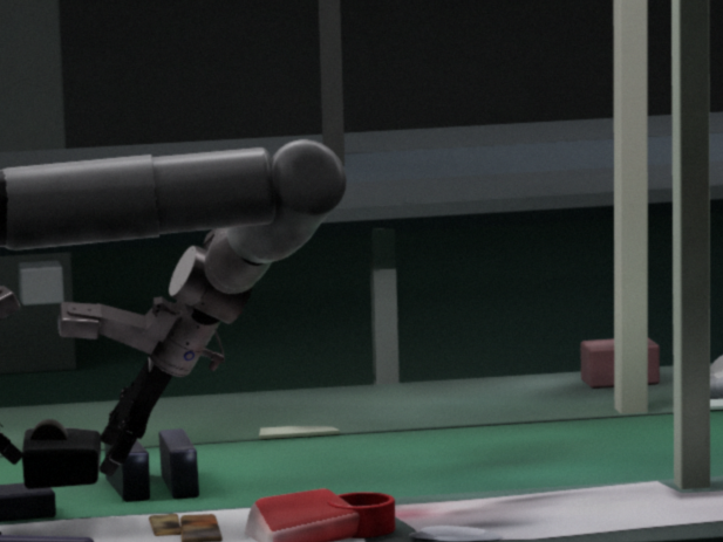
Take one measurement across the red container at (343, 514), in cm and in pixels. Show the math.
Real span ≈ 18.1 cm
Opposite edges: (244, 527), (394, 506)
Apparent span = √((394 − 244)² + (527 − 506)²) = 151 px
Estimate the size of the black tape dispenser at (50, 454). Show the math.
Real span ≈ 9.3 cm
Opposite edges: (22, 454), (100, 454)
Apparent span = 100 − 22 = 78 px
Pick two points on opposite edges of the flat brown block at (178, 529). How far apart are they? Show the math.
Real span ≈ 8.6 cm
Opposite edges: (152, 529), (220, 529)
Apparent span = 220 − 152 = 68 px
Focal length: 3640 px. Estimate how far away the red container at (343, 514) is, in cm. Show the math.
Distance from the camera = focal length × real span ÷ apparent span = 3640 × 18.1 ÷ 151 = 436.3 cm
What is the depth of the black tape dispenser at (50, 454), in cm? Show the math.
Distance from the camera = focal length × real span ÷ apparent span = 3640 × 9.3 ÷ 78 = 434.0 cm
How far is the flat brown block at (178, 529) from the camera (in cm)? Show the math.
Distance from the camera = focal length × real span ÷ apparent span = 3640 × 8.6 ÷ 68 = 460.4 cm
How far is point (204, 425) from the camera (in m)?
4.93
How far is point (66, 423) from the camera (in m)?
4.98
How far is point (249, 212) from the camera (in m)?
3.94
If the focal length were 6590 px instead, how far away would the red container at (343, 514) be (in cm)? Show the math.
Distance from the camera = focal length × real span ÷ apparent span = 6590 × 18.1 ÷ 151 = 789.9 cm
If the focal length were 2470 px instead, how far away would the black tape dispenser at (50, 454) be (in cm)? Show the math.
Distance from the camera = focal length × real span ÷ apparent span = 2470 × 9.3 ÷ 78 = 294.5 cm
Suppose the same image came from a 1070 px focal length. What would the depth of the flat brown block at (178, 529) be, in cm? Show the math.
Distance from the camera = focal length × real span ÷ apparent span = 1070 × 8.6 ÷ 68 = 135.3 cm
